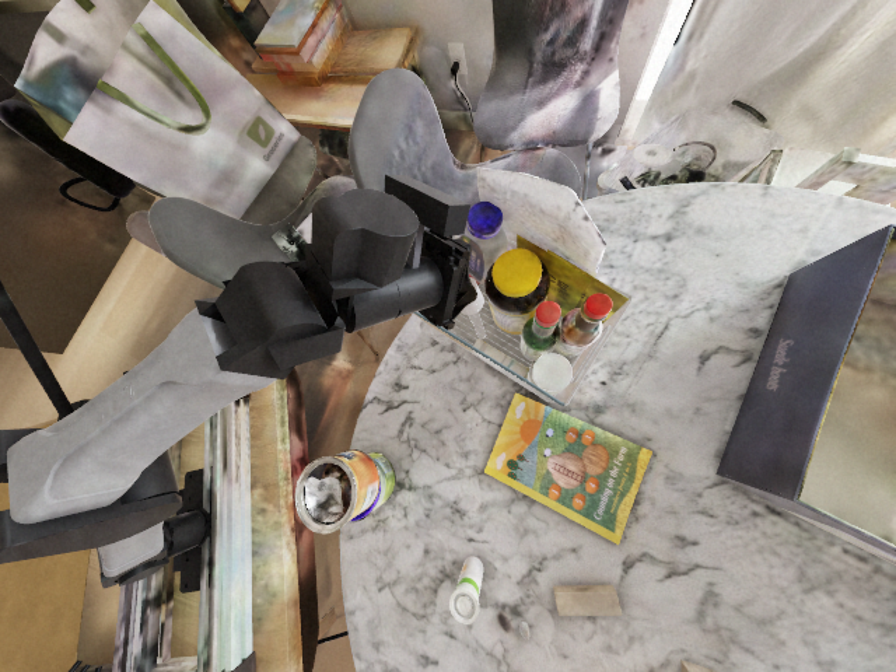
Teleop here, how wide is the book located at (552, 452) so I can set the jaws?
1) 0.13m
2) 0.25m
1
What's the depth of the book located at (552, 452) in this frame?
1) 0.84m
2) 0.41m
2
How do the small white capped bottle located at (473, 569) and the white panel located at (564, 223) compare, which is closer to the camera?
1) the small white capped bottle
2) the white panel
2
